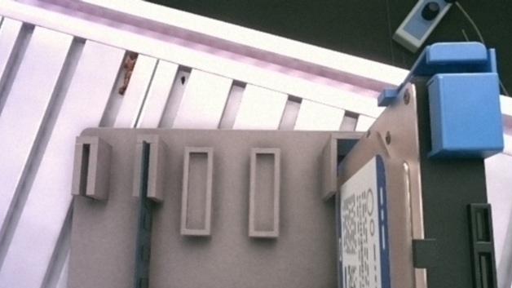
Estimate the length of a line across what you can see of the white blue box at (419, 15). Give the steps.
True size ≈ 7.6 cm
Opposite edges: (411, 9), (434, 27)
Size in pixels = sqrt((434 - 411)^2 + (27 - 9)^2) = 29 px
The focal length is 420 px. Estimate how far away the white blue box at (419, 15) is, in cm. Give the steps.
Depth = focal length * true size / size in pixels = 420 * 7.6 / 29 = 110.1 cm
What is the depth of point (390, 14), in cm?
114.0
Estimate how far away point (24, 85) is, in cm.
30.0
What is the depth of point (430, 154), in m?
0.123
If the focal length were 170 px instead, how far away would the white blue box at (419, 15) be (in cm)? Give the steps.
Depth = focal length * true size / size in pixels = 170 * 7.6 / 29 = 44.6 cm
